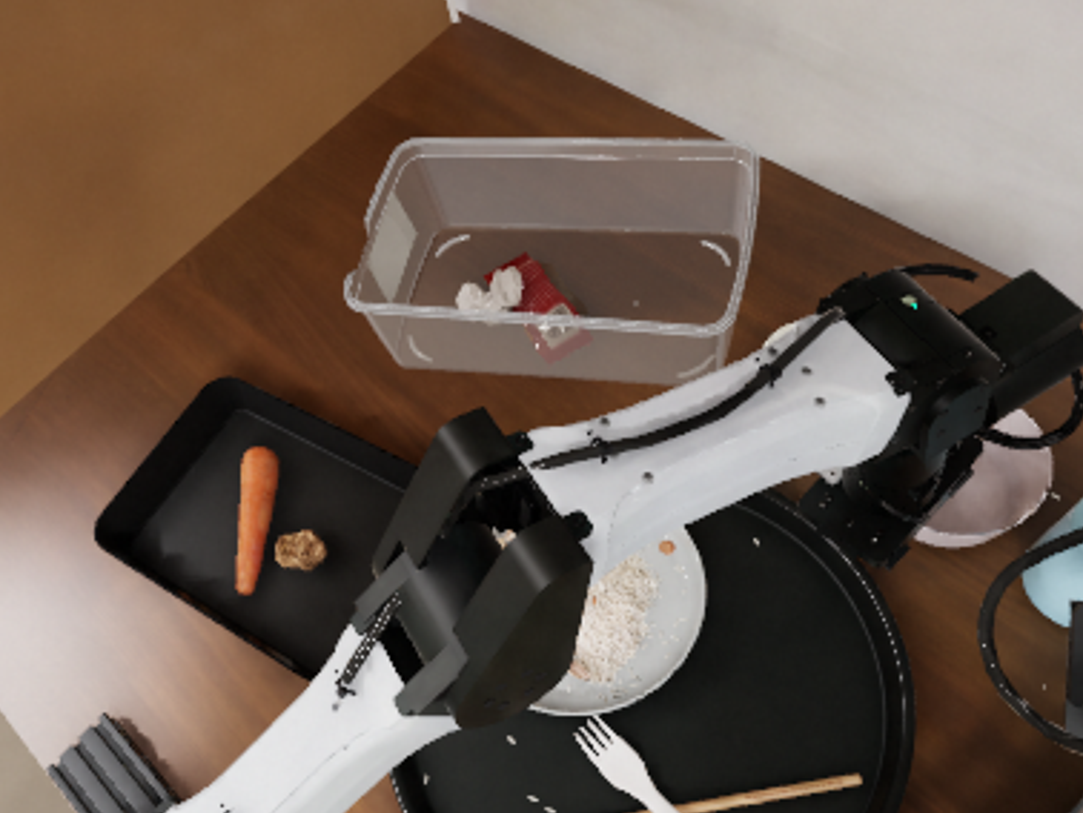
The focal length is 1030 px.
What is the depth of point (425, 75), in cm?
108.6
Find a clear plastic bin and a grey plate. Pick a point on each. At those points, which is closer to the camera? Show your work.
Clear plastic bin: at (574, 196), depth ≈ 90.6 cm
Grey plate: at (634, 677), depth ≈ 73.0 cm
Comparison: 73.0 < 90.6
Closer to the camera: grey plate
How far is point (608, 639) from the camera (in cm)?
73.9
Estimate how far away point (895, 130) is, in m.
0.798
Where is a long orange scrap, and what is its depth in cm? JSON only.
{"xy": [259, 499], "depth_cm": 84.9}
